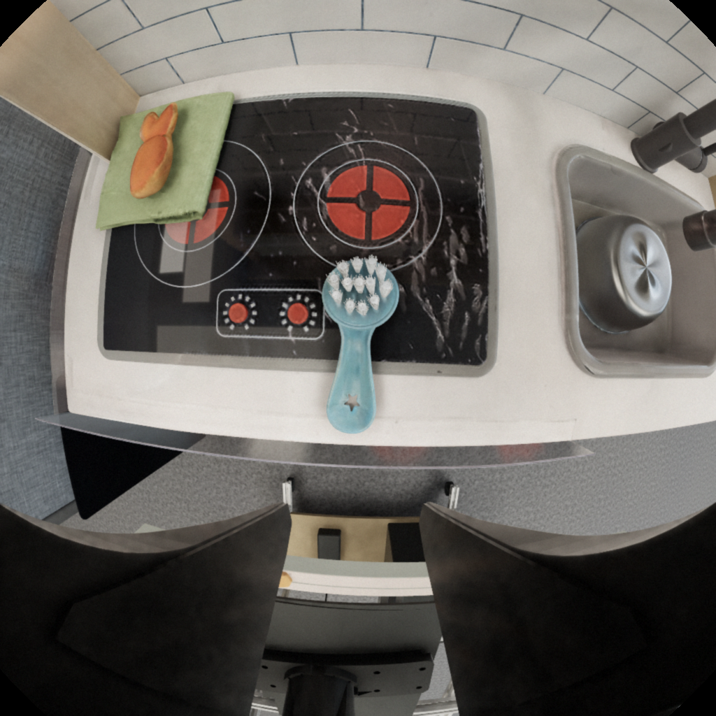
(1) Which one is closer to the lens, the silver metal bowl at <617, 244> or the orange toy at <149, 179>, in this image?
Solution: Closer: the orange toy
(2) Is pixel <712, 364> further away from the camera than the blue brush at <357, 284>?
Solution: yes
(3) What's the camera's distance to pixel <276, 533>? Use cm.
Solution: Its depth is about 8.3 centimetres.
